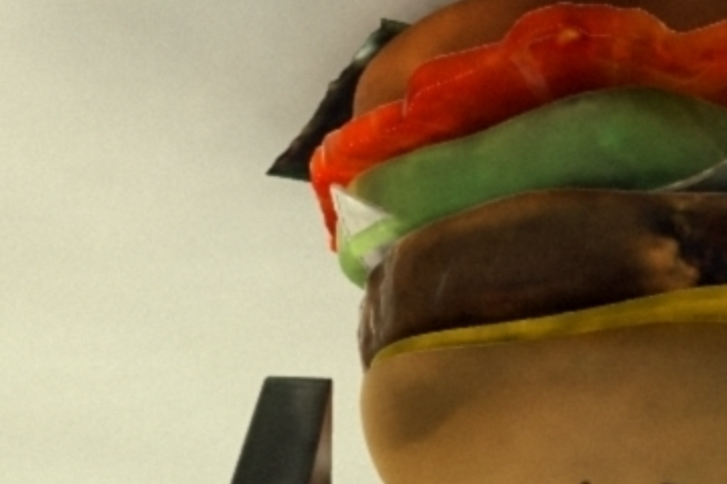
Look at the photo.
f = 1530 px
Q1. How far is the point at (x=343, y=49) laterally from where the fingertips are? Give it in centimetres. Round it. Answer in JSON. Use signs: + is left.
A1. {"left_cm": 4}

Q2. Quick check: fingertips to the point at (x=343, y=49), along the approach axis, how far? Give it in centimetres. Round it. Answer in JSON.
A2. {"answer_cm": 3}

Q3. Up or down, and how much, to bring the fingers in line with the point at (x=343, y=49) in the wrist camera picture? Give it in centimetres. Round it. Answer in JSON. Count up as positive.
A3. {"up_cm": 4}

